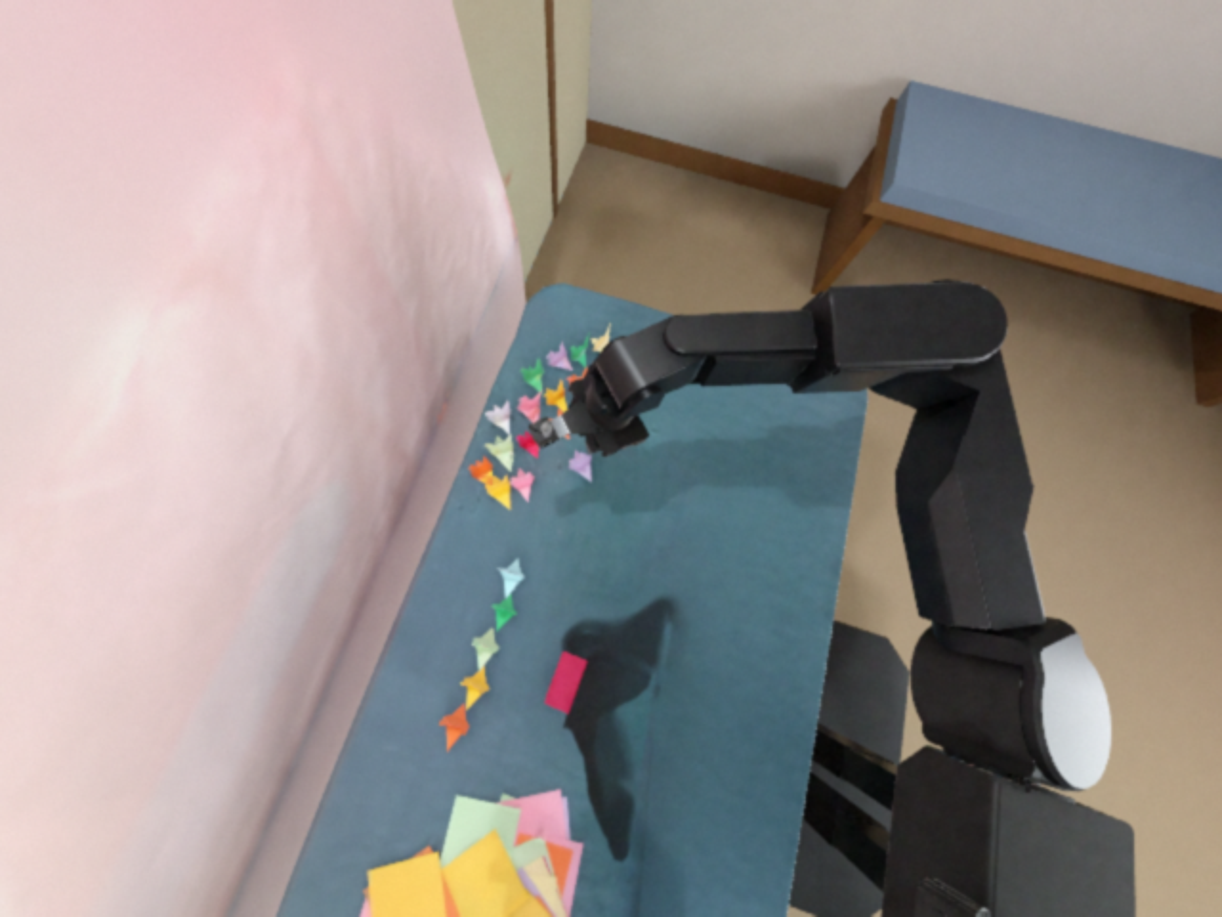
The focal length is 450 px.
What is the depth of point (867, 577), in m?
1.400
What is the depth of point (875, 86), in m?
1.406
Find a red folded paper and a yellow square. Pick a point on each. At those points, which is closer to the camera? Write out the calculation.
Red folded paper: pixel (571, 663), depth ≈ 62.9 cm
Yellow square: pixel (491, 877), depth ≈ 55.7 cm
Depths: 55.7 < 62.9
Answer: yellow square
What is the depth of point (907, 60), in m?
1.324
